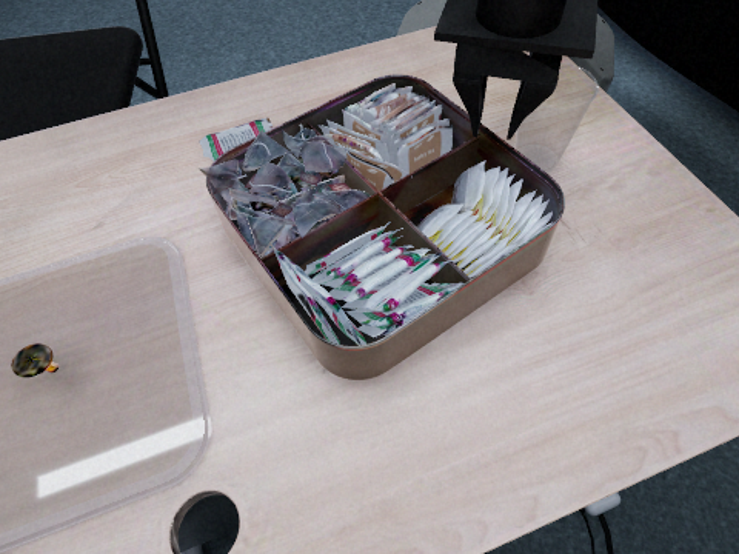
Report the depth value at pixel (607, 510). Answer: 87.0 cm or so.
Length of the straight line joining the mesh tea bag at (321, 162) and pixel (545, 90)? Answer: ~20.7 cm
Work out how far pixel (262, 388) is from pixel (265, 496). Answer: Roughly 8.4 cm.
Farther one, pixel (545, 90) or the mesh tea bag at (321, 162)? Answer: I think the mesh tea bag at (321, 162).
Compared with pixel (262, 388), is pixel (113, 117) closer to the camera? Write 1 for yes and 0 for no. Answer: 0
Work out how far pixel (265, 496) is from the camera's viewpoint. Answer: 36.3 cm, roughly.
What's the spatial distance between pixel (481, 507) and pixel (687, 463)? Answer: Straight line: 80.7 cm.
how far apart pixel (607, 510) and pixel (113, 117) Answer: Straight line: 99.6 cm.
